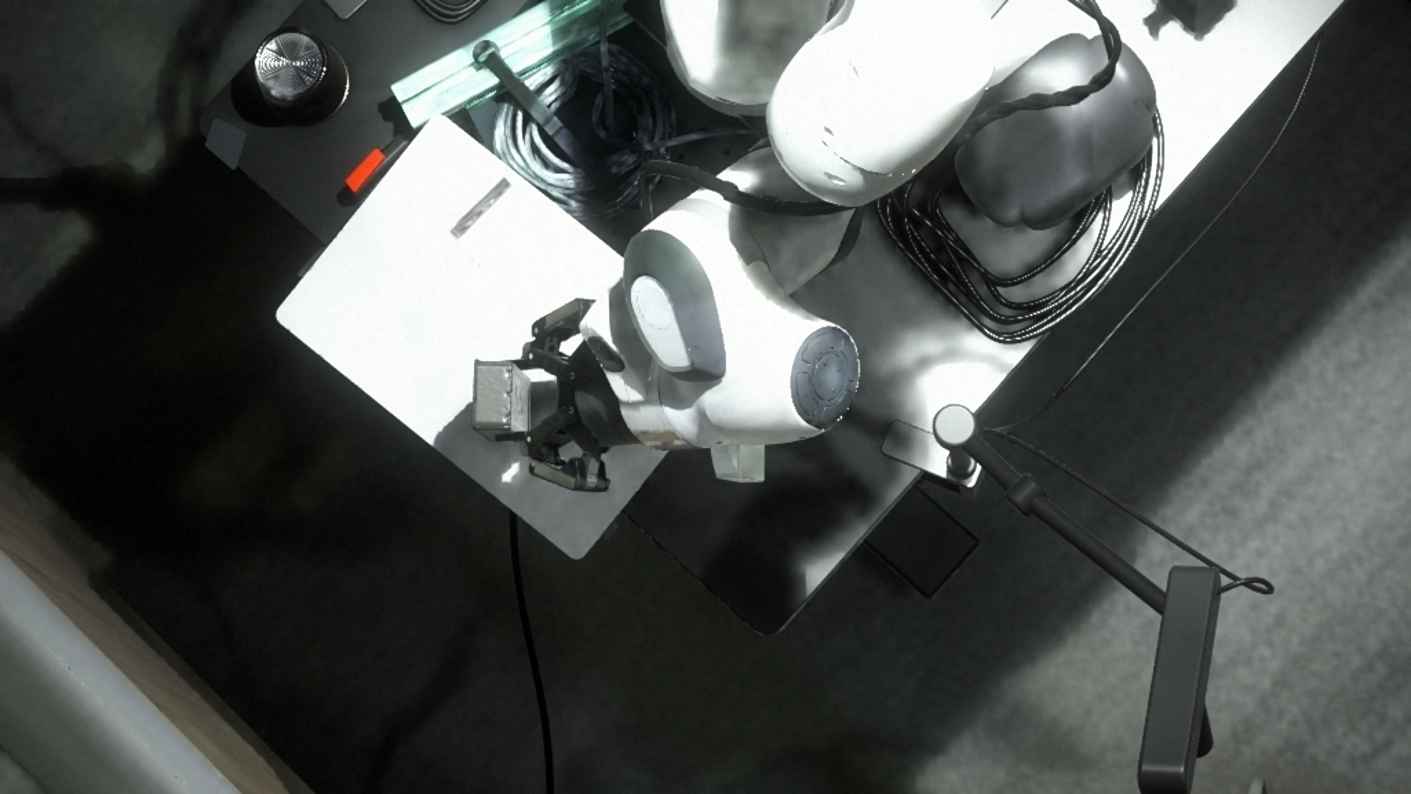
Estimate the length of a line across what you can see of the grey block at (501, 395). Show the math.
True size ≈ 5.3 cm
Opposite edges: (501, 361), (501, 434)
Size in the image = 434 - 361 = 73 px
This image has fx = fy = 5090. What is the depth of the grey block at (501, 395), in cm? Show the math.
Depth = focal length · true size / size in the image = 5090 · 5.3 / 73 = 369.5 cm
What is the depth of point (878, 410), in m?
3.834
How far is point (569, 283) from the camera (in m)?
3.806
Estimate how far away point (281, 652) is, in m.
4.741
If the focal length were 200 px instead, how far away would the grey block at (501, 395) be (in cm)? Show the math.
Depth = focal length · true size / size in the image = 200 · 5.3 / 73 = 14.5 cm
